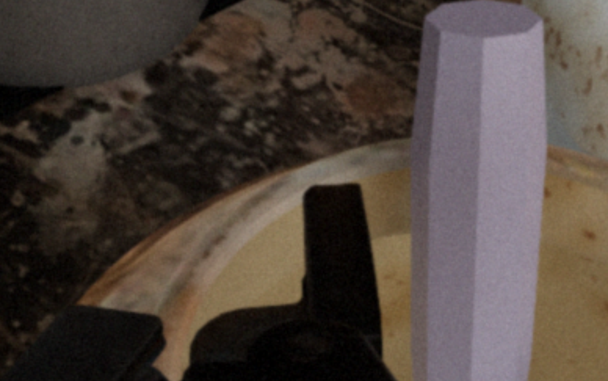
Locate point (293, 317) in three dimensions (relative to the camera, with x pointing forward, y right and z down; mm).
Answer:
(140, -1, 13)

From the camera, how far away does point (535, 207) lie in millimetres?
245

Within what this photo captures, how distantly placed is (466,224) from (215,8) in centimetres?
40.7

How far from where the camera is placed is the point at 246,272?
0.825 ft

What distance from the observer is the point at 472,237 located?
24.0 cm

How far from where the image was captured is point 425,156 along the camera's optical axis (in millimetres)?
240

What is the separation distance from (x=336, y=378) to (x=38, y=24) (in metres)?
0.481

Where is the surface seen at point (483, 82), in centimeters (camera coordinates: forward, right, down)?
(22.8, 3.0, -1.8)

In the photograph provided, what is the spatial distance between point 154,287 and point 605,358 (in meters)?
0.125

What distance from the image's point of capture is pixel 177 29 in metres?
0.613

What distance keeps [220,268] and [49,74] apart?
1.209ft

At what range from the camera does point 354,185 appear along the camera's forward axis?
0.163 m

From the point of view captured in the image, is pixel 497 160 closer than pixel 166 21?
Yes

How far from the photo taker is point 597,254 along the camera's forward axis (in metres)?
0.267

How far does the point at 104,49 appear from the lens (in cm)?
59.1

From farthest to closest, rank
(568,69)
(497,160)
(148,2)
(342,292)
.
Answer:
1. (148,2)
2. (568,69)
3. (497,160)
4. (342,292)

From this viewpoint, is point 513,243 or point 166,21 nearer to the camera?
point 513,243
